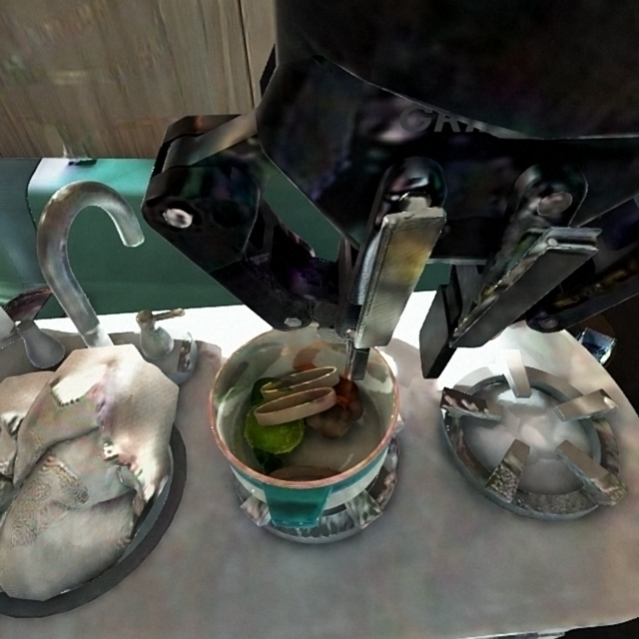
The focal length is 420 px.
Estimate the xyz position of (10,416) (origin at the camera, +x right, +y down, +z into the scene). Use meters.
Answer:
(-0.228, 0.072, 0.309)

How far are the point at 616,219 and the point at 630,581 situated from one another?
0.279m

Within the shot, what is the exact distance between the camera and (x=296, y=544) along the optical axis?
0.956 ft

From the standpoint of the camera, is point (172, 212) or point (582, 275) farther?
point (582, 275)

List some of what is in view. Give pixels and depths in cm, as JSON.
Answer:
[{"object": "beige oval ring", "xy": [301, 399], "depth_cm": 29.7}]

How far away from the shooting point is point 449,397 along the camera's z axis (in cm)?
33.9

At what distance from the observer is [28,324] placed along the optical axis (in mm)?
353

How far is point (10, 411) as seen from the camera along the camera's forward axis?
0.313 m

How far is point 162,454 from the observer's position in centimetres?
33.1

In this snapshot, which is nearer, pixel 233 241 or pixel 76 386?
pixel 233 241

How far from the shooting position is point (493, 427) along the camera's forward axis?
34.8cm

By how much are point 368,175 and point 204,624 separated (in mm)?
295

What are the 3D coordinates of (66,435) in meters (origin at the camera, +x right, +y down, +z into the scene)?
(-0.171, 0.078, 0.283)

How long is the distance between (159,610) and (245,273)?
0.270 metres

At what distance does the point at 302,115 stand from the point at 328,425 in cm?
24.9

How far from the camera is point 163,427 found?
0.337 meters

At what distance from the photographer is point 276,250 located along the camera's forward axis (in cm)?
12.9
